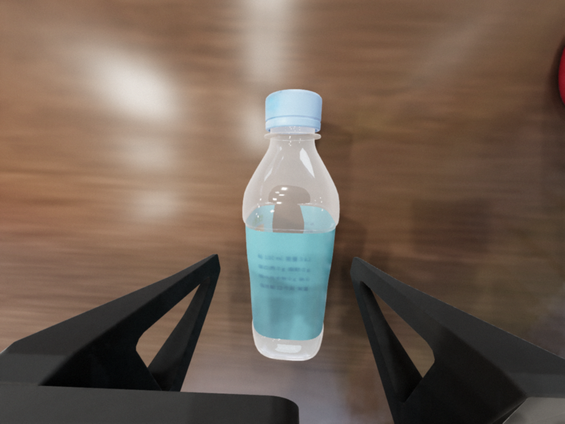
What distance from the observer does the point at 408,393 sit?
0.070m

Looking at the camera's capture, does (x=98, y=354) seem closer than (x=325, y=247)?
Yes

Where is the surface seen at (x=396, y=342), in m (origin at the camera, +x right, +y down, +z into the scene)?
(0.055, 0.063, 0.082)

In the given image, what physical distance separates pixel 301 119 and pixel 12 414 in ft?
0.367

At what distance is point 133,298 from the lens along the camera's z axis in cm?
6.0

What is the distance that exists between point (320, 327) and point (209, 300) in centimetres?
7.3

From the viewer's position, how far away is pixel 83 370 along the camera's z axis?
1.61 inches

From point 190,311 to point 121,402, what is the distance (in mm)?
65

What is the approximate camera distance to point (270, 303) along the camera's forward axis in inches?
4.02

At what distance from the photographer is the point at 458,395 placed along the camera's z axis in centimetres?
4.5

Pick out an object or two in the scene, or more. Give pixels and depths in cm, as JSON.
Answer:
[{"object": "clear water bottle", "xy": [295, 247], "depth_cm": 8.8}]

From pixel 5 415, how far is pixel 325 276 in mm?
100

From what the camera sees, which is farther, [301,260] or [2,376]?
[301,260]

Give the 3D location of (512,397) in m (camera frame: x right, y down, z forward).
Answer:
(0.047, 0.038, 0.035)

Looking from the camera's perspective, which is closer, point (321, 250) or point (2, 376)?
point (2, 376)

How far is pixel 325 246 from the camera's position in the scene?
90 mm

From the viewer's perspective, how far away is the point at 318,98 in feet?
0.274

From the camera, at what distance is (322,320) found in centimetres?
11.1
